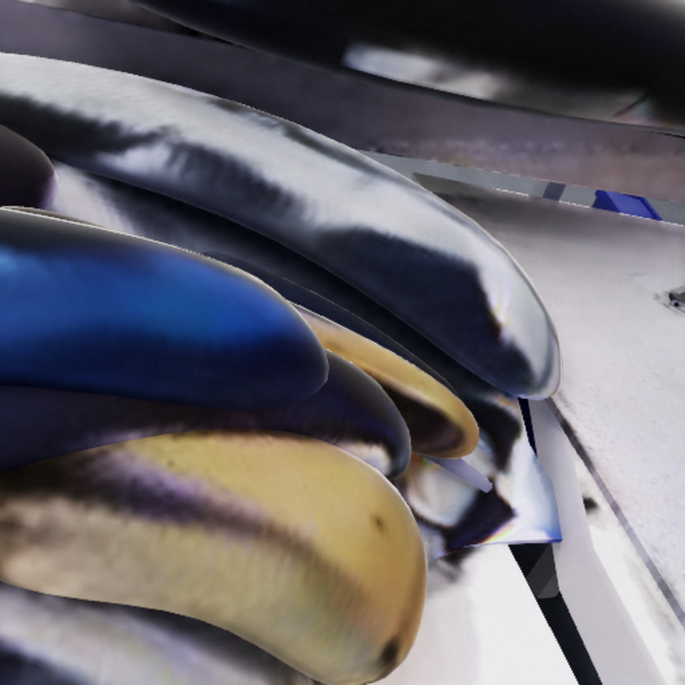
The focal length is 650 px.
**how far away is the point at column 125, row 23 from the camera in this shot
Answer in cm. Tell me briefly.**
Roughly 51.9 cm from the viewpoint.

**Which is closer: the point at column 63, row 650, the point at column 442, row 490? Tell me briefly.**
Going with the point at column 63, row 650.

**which is nearer, the point at column 637, row 494 or the point at column 501, row 681
Answer in a sentence.**
The point at column 501, row 681 sits closer.

**distance the point at column 63, row 650 and the point at column 442, row 490
Answer in cm. Tell me briefly.**
Somewhere around 20.8 cm.

**50 cm: is the point at column 426, row 416 farther than that from the camera? True or false?**
False

**Tell me how far into the scene the point at column 466, row 511 sits, measured from the camera. Answer in cm. Tell me briefly.**
Approximately 35.7 cm.

